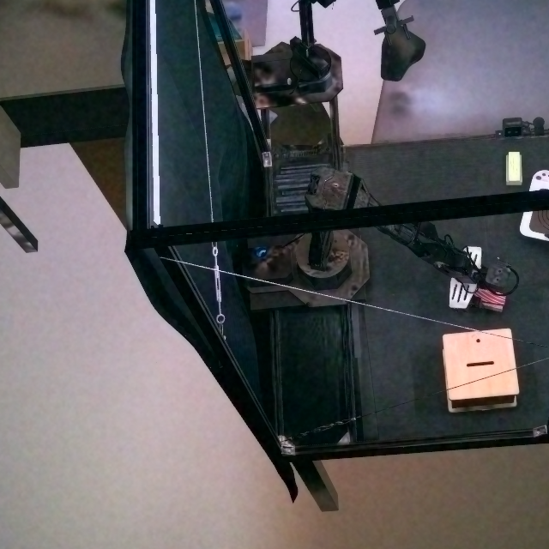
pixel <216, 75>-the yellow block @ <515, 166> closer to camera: Pixel <216, 75>
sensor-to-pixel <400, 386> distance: 9.1 feet
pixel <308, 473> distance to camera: 9.7 feet
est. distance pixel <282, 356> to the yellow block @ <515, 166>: 2.3 feet
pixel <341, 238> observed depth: 9.2 feet
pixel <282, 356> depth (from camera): 9.3 feet
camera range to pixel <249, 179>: 9.9 feet
